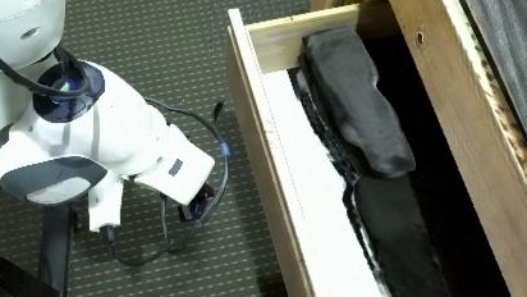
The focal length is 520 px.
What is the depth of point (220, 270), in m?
1.454
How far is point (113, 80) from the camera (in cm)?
50.1
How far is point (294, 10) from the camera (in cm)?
178.6
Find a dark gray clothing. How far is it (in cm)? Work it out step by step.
Pixel: (349, 92)
Edges: (333, 115), (381, 94)
Apparent span = √((381 − 333)² + (115 − 94)²) = 52 px
Real span ≈ 9.0 cm
Depth = focal length × real span ÷ apparent span = 520 × 9.0 ÷ 52 = 90.0 cm
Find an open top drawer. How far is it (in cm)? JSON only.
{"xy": [321, 295], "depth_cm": 69.6}
